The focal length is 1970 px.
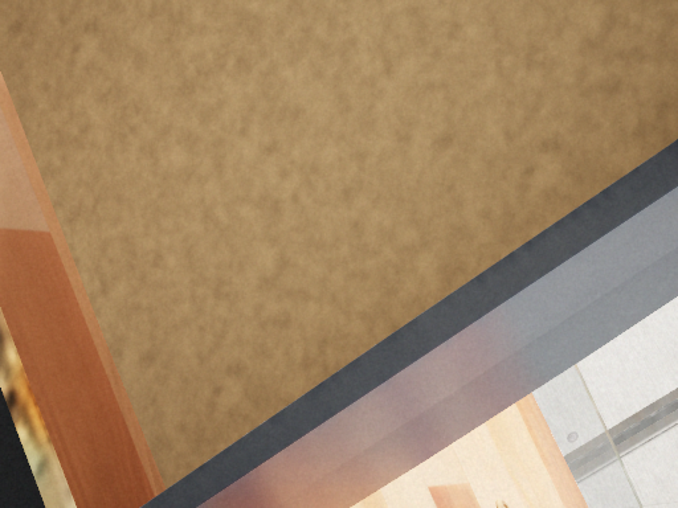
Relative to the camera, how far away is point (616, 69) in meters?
0.528

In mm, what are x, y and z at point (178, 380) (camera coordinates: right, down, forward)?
(-50, 40, 615)

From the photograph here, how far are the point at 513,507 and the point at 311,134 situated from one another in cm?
23.5

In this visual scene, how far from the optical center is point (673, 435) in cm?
214.3

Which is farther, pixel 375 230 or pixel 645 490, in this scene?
pixel 645 490

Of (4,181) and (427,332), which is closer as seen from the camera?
(427,332)

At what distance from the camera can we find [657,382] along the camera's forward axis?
2185mm

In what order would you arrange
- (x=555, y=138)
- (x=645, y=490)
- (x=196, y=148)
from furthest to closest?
1. (x=645, y=490)
2. (x=196, y=148)
3. (x=555, y=138)

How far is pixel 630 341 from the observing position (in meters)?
2.191

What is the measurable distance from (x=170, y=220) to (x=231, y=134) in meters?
0.036

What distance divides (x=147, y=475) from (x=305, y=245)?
91mm

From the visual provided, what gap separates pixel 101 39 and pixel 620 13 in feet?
0.628

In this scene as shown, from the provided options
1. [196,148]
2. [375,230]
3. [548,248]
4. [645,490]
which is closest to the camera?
[548,248]

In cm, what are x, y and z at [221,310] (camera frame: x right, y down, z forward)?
(-3.6, 1.7, 60.6)

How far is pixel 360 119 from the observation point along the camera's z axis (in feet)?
1.894

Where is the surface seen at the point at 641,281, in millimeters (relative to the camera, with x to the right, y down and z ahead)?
(82, 7, 531)

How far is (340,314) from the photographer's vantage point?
0.579 meters

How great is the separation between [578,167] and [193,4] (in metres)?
0.150

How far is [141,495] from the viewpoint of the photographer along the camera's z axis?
0.607 meters

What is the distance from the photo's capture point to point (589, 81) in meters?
0.532

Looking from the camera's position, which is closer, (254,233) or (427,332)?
(427,332)

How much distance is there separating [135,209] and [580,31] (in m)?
0.168

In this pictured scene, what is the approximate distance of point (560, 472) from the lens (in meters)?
0.807
